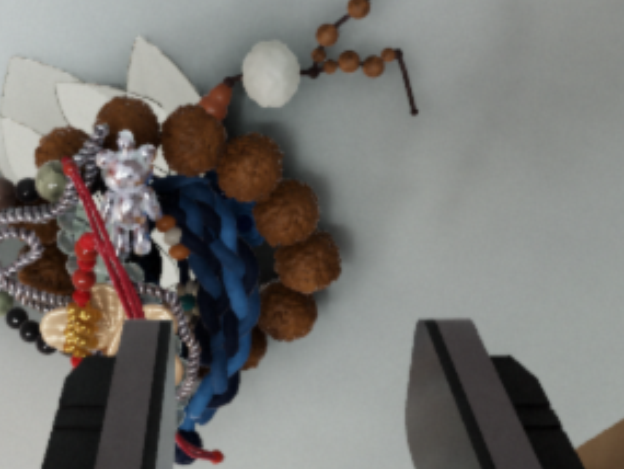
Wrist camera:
<question>The brown bead bracelet at pixel (235, 163) — depth? Answer in inches. Digits only.</question>
<answer>9.8</answer>
<question>The spot at (480, 395) — depth? Answer in inches. Digits only.</question>
<answer>4.5</answer>
<question>The red cord bracelet at pixel (132, 305) — depth? Answer in inches. Digits only.</question>
<answer>8.3</answer>
<question>The spot at (463, 108) — depth? Answer in inches. Digits only.</question>
<answer>10.5</answer>
